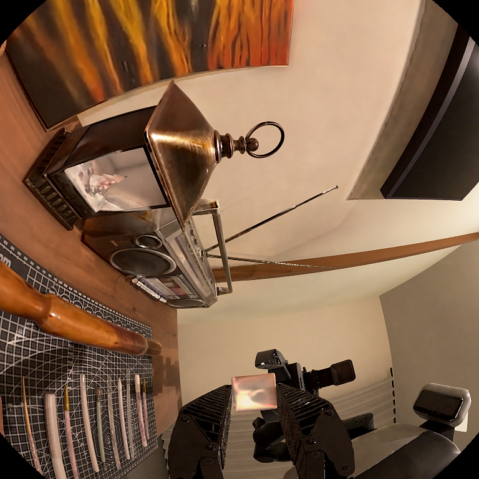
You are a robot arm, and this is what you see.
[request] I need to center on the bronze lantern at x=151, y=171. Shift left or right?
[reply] It's left for the bronze lantern at x=151, y=171.
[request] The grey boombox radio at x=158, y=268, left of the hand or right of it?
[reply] Left, that's it.
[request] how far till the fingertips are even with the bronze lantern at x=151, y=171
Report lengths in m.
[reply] Approximately 0.090 meters.
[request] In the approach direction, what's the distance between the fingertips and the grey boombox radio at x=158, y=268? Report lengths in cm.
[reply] The grey boombox radio at x=158, y=268: 19.1 centimeters.
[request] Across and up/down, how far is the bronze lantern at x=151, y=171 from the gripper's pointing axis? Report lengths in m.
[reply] Move 0.120 meters to the left and 0.204 meters up.
